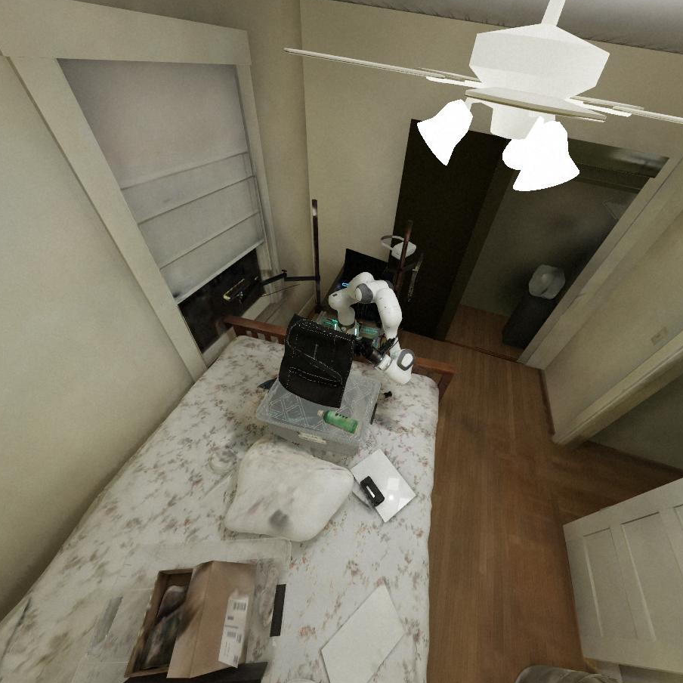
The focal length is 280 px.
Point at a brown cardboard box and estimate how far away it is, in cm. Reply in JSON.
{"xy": [220, 588], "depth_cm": 96.5}
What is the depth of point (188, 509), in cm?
126.6
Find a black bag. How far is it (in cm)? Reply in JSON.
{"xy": [319, 378], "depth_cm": 133.7}
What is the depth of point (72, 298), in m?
1.10
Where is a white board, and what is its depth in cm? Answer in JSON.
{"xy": [381, 486], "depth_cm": 143.6}
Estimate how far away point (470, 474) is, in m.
2.32
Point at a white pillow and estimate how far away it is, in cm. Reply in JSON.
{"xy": [273, 486], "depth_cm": 122.6}
